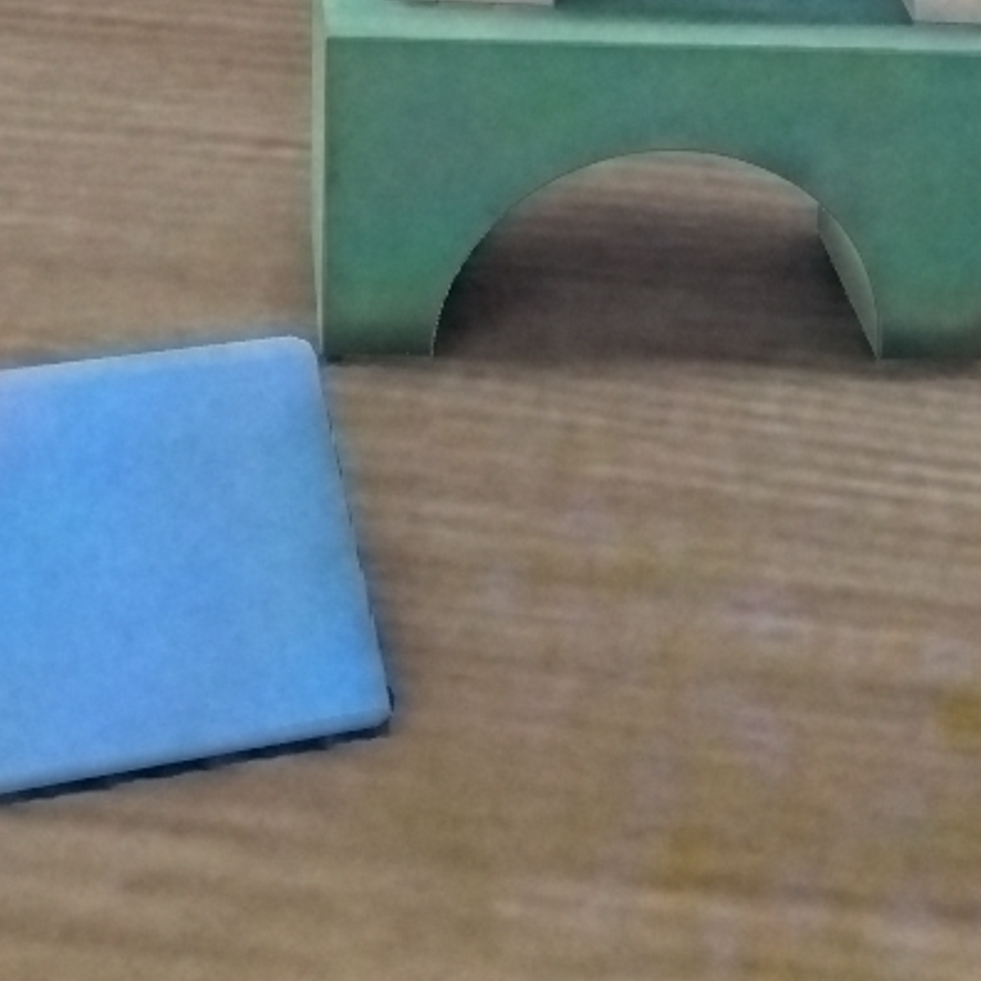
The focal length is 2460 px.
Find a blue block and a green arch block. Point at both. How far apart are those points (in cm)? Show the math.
Blue block: at (110, 608), depth ≈ 16.9 cm
Green arch block: at (395, 122), depth ≈ 20.8 cm
Difference across the image ≈ 4.5 cm
Depth difference = 20.8 - 16.9 = 3.9 cm
Straight-line distance = √(difference across the image² + depth difference²) = √(4.5² + 3.9²) = 6.0 cm
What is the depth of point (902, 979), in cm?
15.7
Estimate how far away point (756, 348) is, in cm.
22.9
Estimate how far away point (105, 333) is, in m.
0.222
